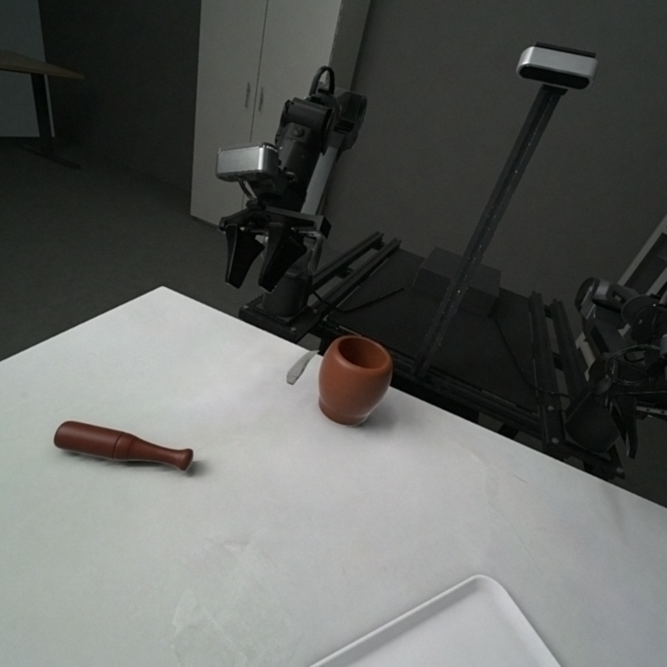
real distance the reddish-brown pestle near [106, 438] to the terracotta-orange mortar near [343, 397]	28.1 cm
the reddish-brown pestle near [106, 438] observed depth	41.6 cm
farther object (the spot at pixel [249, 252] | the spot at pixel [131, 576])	the spot at pixel [249, 252]
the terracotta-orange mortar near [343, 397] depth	52.0 cm
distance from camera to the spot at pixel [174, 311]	69.3 cm
